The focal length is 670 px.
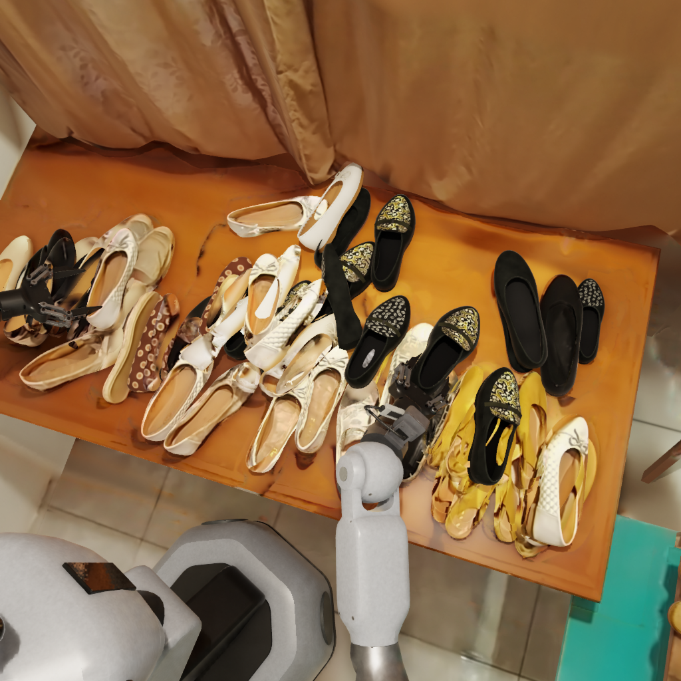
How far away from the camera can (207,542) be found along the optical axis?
181.0cm

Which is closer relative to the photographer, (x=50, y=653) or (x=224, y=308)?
(x=50, y=653)

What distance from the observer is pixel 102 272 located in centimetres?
149.1

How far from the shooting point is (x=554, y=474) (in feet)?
4.02

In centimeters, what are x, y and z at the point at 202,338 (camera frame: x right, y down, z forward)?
(-28.9, -0.5, 139.7)

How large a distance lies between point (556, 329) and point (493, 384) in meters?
0.19

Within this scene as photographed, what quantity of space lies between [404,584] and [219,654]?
0.92m

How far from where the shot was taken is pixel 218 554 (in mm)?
1788

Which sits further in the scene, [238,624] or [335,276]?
[238,624]

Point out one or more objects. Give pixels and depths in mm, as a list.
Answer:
- white flat shoe [191,438]: 1376 mm
- black flat shoe [376,334]: 1393 mm

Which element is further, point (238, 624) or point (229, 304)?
point (238, 624)

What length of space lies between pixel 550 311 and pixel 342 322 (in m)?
0.43

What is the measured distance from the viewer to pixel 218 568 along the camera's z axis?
5.818 feet

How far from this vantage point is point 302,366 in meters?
1.42

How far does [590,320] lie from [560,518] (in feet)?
1.34

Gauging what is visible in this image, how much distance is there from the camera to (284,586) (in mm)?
1743

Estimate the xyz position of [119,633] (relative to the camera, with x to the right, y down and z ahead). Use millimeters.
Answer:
(-294, 389, 886)

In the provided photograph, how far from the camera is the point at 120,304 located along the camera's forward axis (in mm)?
1451
